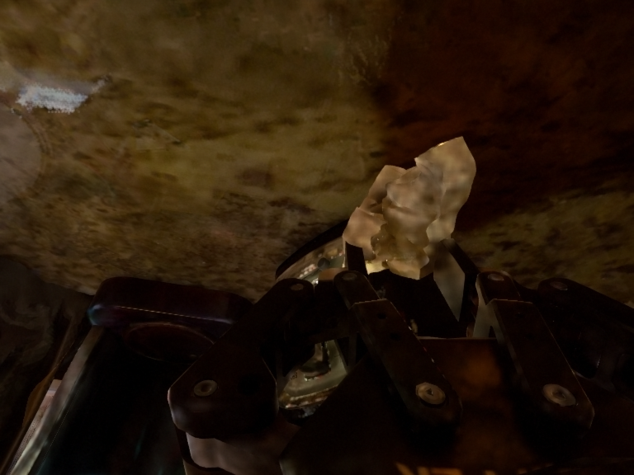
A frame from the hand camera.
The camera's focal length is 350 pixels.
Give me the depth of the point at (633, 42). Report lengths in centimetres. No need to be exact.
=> 22 centimetres.
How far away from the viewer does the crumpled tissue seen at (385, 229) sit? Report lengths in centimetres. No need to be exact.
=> 16 centimetres.
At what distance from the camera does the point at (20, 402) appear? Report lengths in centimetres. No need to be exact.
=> 45 centimetres.
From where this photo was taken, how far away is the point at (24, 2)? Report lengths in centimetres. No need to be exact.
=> 22 centimetres.
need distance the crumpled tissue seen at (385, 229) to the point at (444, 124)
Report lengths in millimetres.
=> 149 millimetres.
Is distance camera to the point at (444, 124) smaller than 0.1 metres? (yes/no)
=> No.
